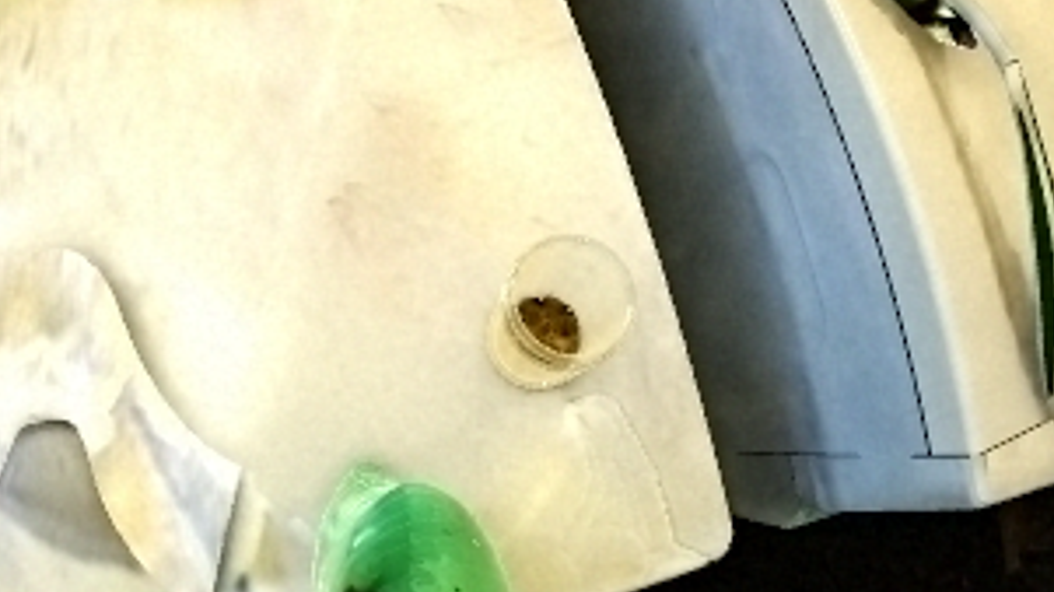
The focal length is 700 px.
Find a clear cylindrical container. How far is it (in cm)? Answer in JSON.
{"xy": [607, 313], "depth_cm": 27.5}
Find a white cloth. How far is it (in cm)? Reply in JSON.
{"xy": [33, 366], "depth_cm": 30.5}
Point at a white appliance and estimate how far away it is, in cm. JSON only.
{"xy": [873, 485], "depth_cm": 33.8}
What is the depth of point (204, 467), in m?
0.318
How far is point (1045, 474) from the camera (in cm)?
25.5
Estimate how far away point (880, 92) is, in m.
0.274
